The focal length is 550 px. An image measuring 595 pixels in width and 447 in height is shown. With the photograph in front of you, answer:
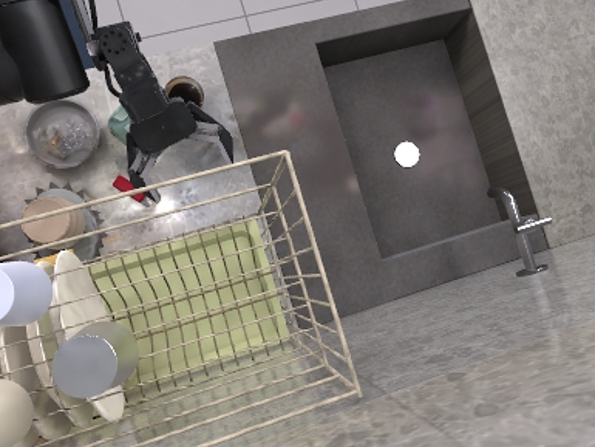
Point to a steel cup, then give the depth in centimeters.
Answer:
(95, 350), 51.8 centimeters

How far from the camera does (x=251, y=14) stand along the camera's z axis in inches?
76.11

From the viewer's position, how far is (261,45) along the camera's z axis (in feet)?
3.670

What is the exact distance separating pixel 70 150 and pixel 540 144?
3.125ft

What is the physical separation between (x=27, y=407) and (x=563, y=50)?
1211 millimetres

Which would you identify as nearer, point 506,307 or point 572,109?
point 506,307

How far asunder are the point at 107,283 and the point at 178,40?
121.7 cm

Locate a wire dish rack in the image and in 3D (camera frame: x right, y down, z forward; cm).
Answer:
[342,379], at (4.3, 15.0, 52.8)

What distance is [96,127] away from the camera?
1032mm

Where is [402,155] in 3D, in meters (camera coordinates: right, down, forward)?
(0.249, -0.160, 1.297)

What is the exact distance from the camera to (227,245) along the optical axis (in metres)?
0.940

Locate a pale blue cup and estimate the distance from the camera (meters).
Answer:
(0,300), 0.503 meters

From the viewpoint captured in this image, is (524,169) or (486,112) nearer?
(524,169)

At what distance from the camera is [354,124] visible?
129.0cm

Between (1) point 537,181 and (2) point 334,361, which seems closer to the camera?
(2) point 334,361

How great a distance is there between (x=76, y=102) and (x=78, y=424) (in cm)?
60.1

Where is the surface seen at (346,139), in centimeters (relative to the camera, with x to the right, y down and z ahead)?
(11.6, -19.4, 128.4)

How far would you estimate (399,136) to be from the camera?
130.1 centimetres

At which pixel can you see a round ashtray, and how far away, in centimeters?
(74, 136), 104.6 centimeters

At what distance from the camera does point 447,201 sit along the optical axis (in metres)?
1.300

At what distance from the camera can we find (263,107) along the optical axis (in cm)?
110.6
